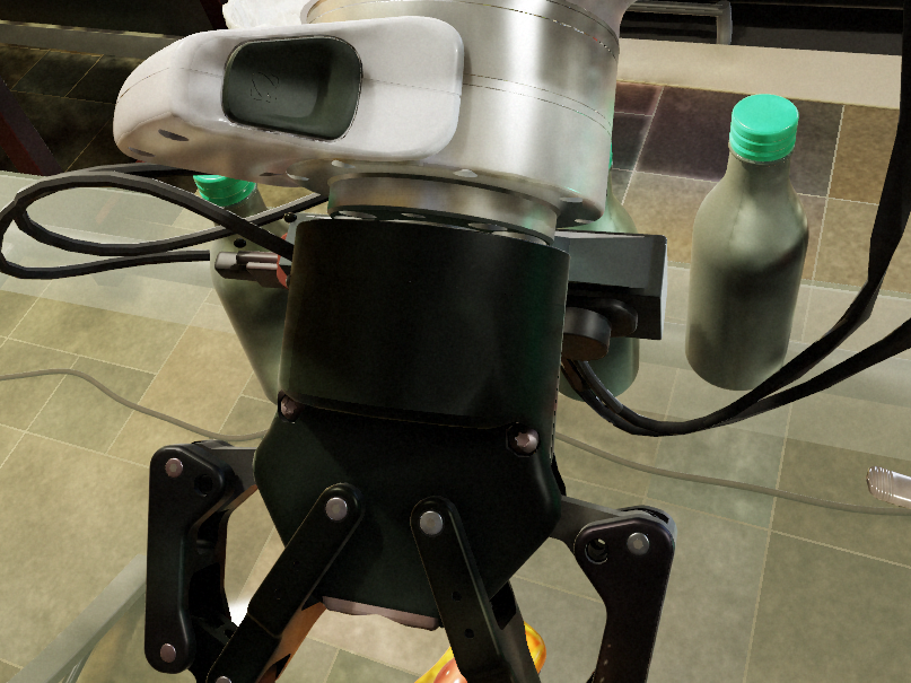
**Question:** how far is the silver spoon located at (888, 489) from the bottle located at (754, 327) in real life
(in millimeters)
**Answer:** 100

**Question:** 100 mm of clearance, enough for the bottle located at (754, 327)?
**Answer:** yes

